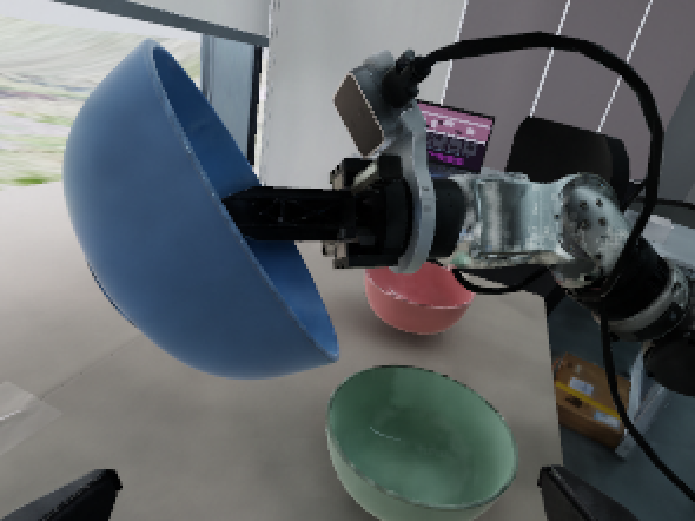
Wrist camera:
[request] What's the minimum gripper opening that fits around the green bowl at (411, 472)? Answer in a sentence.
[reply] I'd put it at 13.1 cm.
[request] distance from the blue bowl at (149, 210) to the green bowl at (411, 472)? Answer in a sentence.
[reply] The distance is about 28.0 cm.
